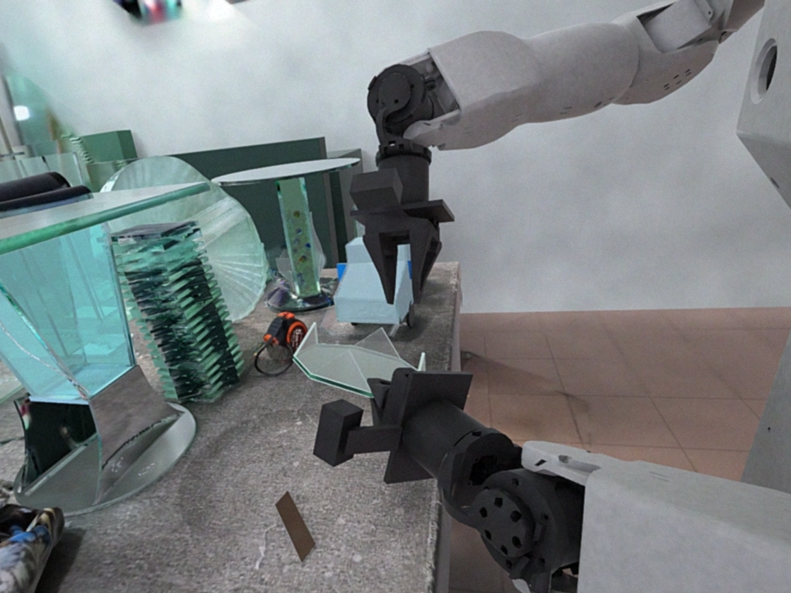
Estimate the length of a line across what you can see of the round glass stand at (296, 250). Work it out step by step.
Actual span ≈ 29.2 cm
Endpoints: (285, 163), (304, 312)
Span in the image = √((304 - 285)² + (312 - 163)²) = 150 px
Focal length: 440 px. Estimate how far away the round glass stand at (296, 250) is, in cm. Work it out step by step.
Depth = focal length × actual span / span in the image = 440 × 29.2 / 150 = 85.7 cm
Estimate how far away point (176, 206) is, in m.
0.721
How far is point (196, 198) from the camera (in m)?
0.720
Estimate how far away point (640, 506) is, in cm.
20.2
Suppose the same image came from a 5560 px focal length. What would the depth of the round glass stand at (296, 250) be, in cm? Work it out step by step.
Depth = focal length × actual span / span in the image = 5560 × 29.2 / 150 = 1082.3 cm
